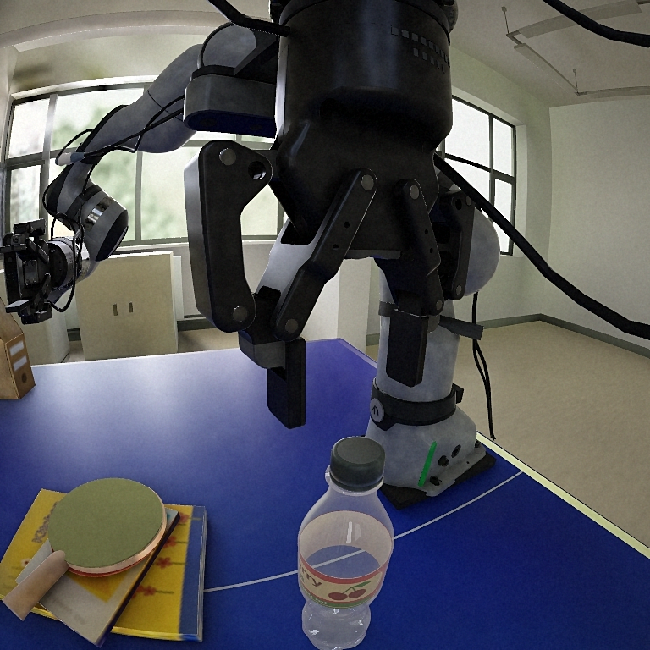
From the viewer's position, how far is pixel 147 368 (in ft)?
2.69

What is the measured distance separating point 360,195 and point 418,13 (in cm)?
7.7

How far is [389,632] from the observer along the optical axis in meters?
0.23

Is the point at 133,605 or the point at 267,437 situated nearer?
the point at 133,605

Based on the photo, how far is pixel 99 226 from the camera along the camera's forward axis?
473 millimetres

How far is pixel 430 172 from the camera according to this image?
13.7cm

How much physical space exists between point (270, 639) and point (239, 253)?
34.7cm

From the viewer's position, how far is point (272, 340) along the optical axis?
0.12 m

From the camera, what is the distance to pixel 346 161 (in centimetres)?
11.1

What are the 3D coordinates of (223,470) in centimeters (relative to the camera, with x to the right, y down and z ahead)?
(-15.9, 22.7, 47.4)

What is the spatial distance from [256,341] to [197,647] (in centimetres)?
32.7

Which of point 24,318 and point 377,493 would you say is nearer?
point 24,318

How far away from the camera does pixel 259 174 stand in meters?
0.10

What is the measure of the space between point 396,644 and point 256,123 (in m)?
0.44

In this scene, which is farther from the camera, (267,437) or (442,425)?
(267,437)

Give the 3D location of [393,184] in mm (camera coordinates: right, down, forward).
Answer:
(28, -57, 126)

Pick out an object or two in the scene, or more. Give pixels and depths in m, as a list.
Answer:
- clear plastic bottle (353, 574): 0.159 m
- table tennis paddle (107, 540): 0.256 m
- yellow book (183, 565): 0.275 m

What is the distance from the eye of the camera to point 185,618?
8.39 inches
